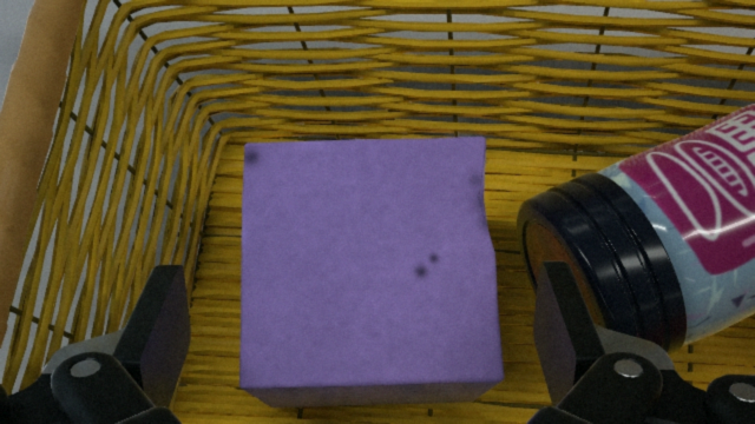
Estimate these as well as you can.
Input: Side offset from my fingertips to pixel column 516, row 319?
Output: From here, 4.4 centimetres right.
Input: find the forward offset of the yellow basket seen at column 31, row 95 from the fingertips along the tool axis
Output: 1.1 centimetres forward.
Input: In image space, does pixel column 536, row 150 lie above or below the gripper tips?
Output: In the picture, pixel column 536, row 150 is above the gripper tips.
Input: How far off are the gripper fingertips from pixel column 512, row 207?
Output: Pixel column 512, row 207 is 7.2 centimetres away.
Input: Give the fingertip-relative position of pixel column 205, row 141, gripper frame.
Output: 4.9 centimetres left, 0.8 centimetres up and 6.3 centimetres forward in the gripper frame.
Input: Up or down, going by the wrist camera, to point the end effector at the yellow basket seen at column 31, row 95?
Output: Up, in the image.
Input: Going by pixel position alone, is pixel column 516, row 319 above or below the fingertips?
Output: In the image, pixel column 516, row 319 is below the fingertips.
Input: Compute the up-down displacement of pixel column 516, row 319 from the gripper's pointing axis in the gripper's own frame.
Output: Approximately 3.5 centimetres down.
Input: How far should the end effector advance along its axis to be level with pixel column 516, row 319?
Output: 3.1 centimetres or so.
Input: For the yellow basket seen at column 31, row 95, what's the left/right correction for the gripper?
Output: Approximately 7.6 centimetres left.
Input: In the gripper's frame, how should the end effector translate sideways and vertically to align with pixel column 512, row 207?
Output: The sideways and vertical offset from the gripper's axis to pixel column 512, row 207 is 4.5 centimetres right and 1.0 centimetres down.
